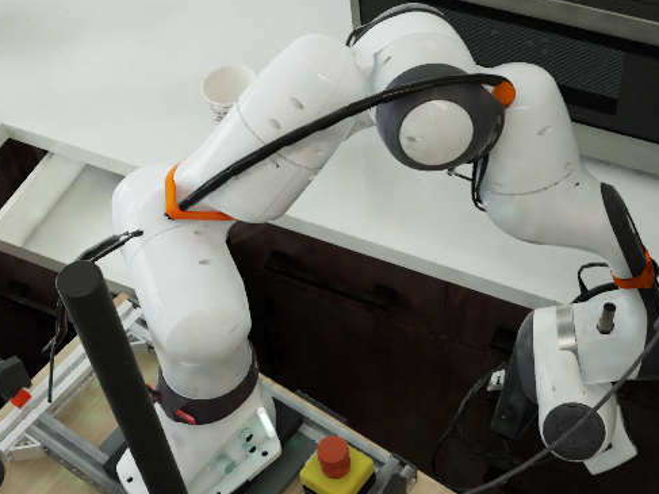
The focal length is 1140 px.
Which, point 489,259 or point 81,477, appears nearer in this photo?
point 81,477

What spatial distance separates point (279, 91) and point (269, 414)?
0.507 metres

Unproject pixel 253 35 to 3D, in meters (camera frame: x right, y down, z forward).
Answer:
(-0.133, -0.371, 2.010)

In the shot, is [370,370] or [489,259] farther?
[370,370]

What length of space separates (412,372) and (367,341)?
94 mm

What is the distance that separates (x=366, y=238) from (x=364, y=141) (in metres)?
0.201

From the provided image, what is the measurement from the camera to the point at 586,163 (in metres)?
1.759

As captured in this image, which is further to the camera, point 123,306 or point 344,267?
point 344,267

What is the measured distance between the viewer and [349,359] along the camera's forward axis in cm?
200.6

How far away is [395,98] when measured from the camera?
3.374 ft

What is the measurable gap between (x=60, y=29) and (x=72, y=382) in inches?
30.69

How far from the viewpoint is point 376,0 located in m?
1.693

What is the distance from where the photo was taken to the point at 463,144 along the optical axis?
1.059 m

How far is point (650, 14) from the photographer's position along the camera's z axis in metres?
1.510

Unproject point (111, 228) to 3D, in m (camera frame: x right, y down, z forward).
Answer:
(-0.376, -0.033, 1.959)

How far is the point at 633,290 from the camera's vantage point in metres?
1.243

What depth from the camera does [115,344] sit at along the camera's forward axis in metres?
0.756
